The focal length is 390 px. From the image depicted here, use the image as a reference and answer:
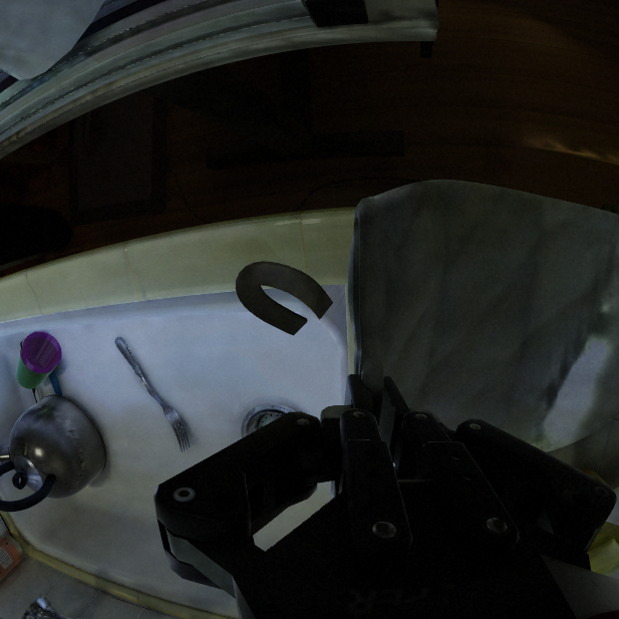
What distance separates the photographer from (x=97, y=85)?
0.282m

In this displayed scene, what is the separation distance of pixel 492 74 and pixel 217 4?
1.101 meters

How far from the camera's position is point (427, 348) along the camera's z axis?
22.7 cm

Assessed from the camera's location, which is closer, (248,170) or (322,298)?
(322,298)

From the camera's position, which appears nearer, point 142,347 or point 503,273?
point 503,273

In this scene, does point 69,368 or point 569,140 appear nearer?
point 69,368

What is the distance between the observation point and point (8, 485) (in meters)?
0.556

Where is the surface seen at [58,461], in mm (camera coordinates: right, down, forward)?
(-426, 238, 518)

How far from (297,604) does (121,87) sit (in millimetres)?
390

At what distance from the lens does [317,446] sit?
0.367 ft

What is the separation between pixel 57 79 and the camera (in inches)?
10.01

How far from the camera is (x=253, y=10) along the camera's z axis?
0.700 ft

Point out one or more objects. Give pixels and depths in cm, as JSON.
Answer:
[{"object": "green purple cup", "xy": [45, 353], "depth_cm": 61.0}, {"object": "silver kettle", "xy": [51, 431], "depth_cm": 53.0}]

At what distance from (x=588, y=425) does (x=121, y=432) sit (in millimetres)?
685

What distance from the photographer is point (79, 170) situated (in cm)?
134.5

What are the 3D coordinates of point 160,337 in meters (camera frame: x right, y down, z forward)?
(-0.224, 0.037, 0.551)

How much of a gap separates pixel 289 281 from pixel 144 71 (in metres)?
0.278

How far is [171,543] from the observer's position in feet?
0.248
